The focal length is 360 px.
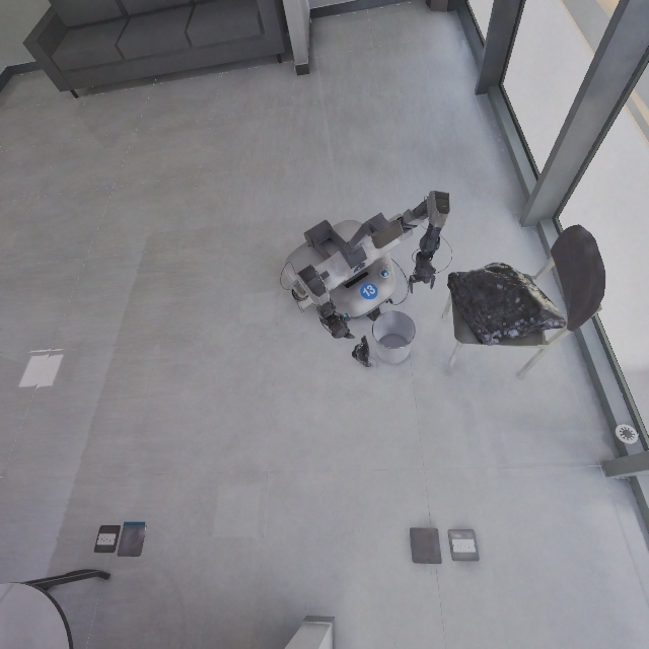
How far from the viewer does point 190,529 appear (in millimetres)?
1803

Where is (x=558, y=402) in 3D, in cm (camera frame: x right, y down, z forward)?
(118.7, 39.4, 182.3)

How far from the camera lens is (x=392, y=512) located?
170.5cm

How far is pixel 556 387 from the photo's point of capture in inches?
73.06

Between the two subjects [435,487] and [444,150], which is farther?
[444,150]

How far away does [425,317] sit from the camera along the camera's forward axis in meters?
2.152

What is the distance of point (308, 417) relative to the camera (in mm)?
1978

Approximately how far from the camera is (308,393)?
2041 millimetres

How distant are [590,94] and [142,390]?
109.79 inches

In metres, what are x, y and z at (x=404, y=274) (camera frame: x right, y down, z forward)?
(0.511, -0.322, 2.302)

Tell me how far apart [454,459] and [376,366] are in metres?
0.618

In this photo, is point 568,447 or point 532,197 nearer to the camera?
point 568,447

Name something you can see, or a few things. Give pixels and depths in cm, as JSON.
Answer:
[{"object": "black bag", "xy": [478, 292], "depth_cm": 163.9}, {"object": "grey trash bin", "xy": [394, 332], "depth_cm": 211.0}, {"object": "dark chair", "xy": [589, 271], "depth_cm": 127.6}]

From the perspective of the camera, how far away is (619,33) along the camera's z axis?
1402mm

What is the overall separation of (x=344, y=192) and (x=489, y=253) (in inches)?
45.33

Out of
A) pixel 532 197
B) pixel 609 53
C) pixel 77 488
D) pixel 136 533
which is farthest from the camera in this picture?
pixel 532 197

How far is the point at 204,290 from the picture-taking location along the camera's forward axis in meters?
2.504

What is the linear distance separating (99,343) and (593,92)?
10.071ft
